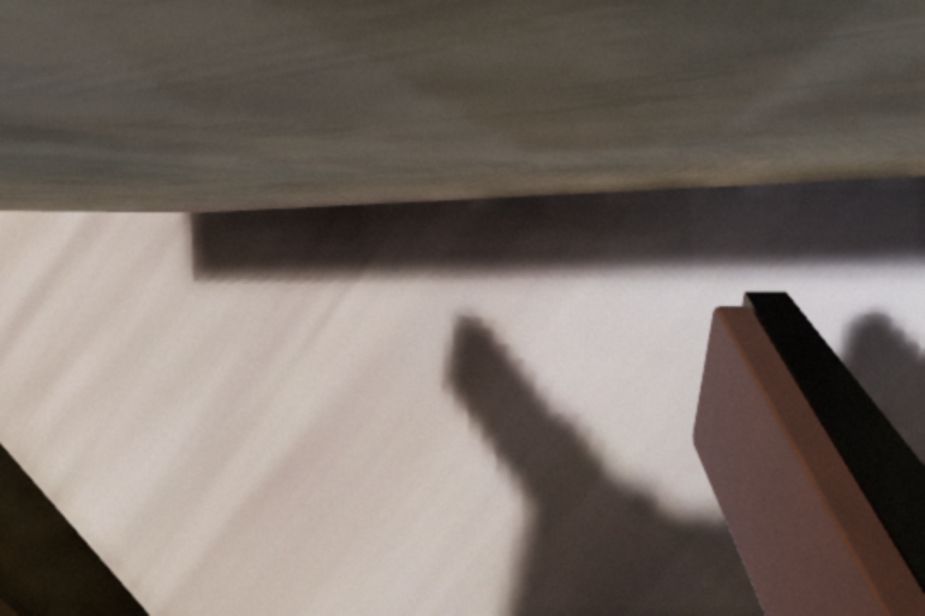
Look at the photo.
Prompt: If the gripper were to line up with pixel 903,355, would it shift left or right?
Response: Right.

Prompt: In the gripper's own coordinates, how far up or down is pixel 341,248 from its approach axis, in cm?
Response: Down 4.9 centimeters.

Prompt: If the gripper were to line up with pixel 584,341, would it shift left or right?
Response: Right.

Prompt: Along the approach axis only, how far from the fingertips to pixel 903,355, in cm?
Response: ~7.5 centimeters.

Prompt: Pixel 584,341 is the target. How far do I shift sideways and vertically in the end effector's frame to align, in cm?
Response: Right 4.7 centimeters, then down 5.5 centimeters.

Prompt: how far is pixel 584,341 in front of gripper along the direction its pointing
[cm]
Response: ~9.9 centimeters.

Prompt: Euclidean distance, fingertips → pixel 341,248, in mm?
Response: ~137 millimeters.

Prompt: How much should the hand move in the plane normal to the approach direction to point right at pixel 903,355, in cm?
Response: Right 9.7 centimeters, then down 4.4 centimeters.

